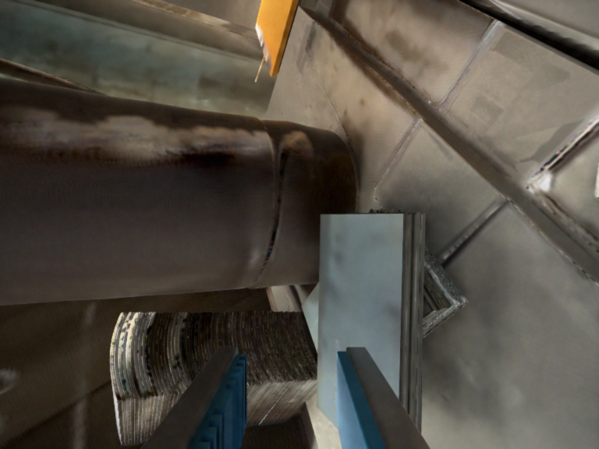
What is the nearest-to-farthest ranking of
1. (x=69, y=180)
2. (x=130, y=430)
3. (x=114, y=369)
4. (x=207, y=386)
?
(x=207, y=386) → (x=69, y=180) → (x=114, y=369) → (x=130, y=430)

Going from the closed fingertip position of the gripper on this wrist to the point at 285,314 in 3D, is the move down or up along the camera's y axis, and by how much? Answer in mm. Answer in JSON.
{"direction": "down", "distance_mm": 38}

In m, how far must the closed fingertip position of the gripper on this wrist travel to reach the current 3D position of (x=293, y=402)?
0.233

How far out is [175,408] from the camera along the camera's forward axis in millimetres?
61

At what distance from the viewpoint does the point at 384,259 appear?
0.134 metres

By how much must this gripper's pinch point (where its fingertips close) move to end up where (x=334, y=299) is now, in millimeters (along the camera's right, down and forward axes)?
(21, -8, 75)

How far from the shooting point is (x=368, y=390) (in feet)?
0.221

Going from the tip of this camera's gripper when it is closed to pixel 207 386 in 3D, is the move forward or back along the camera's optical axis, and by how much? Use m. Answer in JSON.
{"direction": "back", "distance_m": 0.023}

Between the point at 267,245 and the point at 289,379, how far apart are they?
0.120m

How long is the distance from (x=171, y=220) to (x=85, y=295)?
7.8 cm

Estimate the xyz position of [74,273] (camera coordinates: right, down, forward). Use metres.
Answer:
(-0.125, 0.027, 0.174)

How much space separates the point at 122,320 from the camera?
0.794ft

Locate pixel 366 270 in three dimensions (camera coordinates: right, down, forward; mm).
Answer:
(31, 22, 145)

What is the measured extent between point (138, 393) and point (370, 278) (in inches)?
7.16

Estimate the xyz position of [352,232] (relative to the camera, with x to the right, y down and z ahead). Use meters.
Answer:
(0.026, 0.004, 0.154)

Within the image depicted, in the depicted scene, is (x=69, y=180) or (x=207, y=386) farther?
(x=69, y=180)

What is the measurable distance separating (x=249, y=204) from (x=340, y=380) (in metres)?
0.132

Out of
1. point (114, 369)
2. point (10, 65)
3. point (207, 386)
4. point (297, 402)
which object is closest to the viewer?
point (207, 386)

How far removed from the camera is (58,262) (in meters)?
0.166

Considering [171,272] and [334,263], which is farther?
[171,272]

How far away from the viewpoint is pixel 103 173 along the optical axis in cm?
16.4

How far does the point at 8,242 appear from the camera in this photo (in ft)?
0.498

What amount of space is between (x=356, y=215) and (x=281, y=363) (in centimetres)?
16.8

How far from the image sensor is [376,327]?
138mm

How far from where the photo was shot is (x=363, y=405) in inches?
2.48

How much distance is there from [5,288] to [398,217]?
0.672 ft
